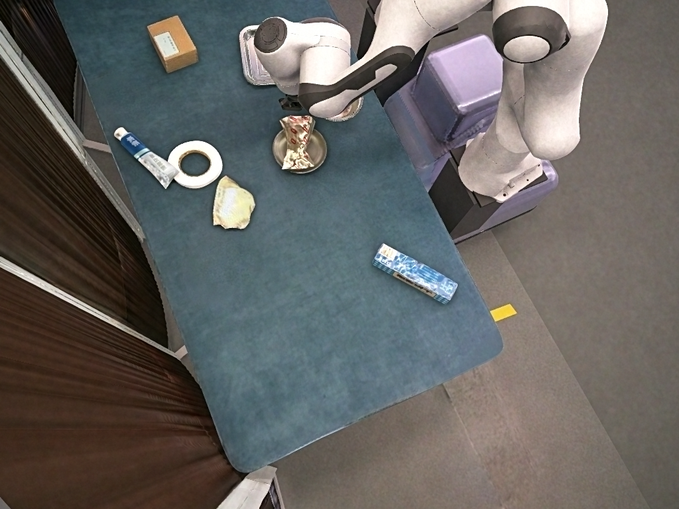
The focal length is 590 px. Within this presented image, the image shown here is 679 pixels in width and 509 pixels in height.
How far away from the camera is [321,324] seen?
135.8 centimetres

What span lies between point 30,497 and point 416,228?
1188mm

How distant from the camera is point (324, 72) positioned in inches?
42.41

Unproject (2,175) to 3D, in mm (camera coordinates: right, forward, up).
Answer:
(-494, 863, 116)

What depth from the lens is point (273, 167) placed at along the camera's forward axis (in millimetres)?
1465

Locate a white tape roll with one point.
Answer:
[178, 158]

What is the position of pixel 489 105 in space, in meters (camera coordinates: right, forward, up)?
(0.400, 1.571, 0.398)

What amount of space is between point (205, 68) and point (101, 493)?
1278 mm

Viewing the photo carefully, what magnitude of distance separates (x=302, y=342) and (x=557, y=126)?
0.706m

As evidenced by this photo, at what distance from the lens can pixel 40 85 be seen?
1.835 metres

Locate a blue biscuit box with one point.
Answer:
(393, 266)

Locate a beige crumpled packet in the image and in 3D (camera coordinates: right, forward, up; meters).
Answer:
[225,213], at (-0.269, 1.388, 0.096)

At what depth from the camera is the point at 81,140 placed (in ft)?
7.175

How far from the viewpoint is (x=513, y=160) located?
134.1 centimetres

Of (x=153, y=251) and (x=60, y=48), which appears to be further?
(x=60, y=48)

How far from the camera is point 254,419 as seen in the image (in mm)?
1280

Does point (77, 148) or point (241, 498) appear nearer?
point (241, 498)

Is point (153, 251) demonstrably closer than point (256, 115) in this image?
Yes

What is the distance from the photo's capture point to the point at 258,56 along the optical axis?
110.5 cm

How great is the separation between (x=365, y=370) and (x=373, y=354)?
0.134 ft

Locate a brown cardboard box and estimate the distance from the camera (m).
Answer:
[171, 50], 1.470 m
